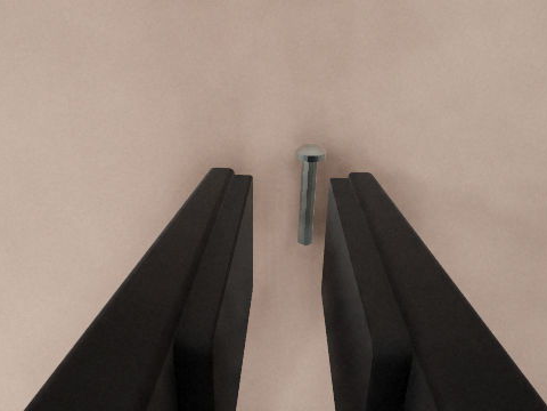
Figure out whether point (135, 211) or point (365, 195) is nearer the camera. -> That would be point (365, 195).
Distance of point (3, 97) from the lens (centimetres)? -> Its depth is about 7.9 cm.
what is distance between point (135, 211) and point (13, 80)
(in centimetres) -> Around 3.1 cm, point to point.
Say the depth of point (15, 130). (in centimetres) -> Roughly 8.1 cm from the viewpoint.
How far is point (156, 169) from me, looking through this camera (centimetres)? -> Maybe 8.3 cm.
Tell me how far it is between point (156, 169) and point (3, 97). (in centimetres) -> Just about 2.9 cm.
What's the distance to point (31, 203) from the camera position (centimetres)? -> I'd say 8.7 cm.
Where along the depth axis is point (13, 80), counting from the camera (centimetres)? -> Around 7.8 cm.
